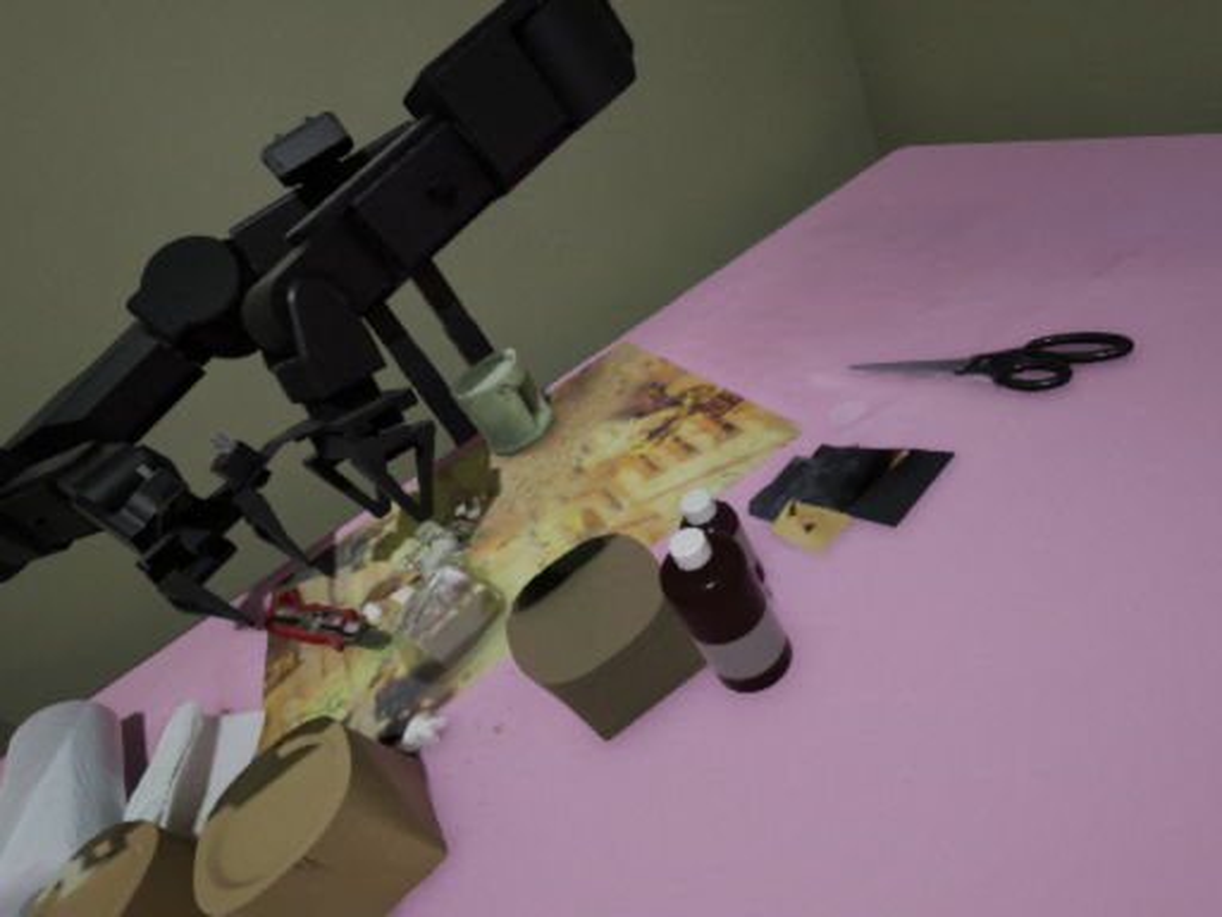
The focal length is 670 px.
<question>how wide would u say the pale green cylindrical container at x=511, y=421 is
(Unit: meters)</question>
<answer>I'd put it at 0.078 m.</answer>
<question>how wide would u say the large dark bottle at x=726, y=617 is
(Unit: meters)</question>
<answer>I'd put it at 0.043 m.</answer>
<question>Estimate depth: the olive-brown tapered block at x=607, y=622. (Unit: meters)</question>
<answer>Roughly 0.359 m.</answer>
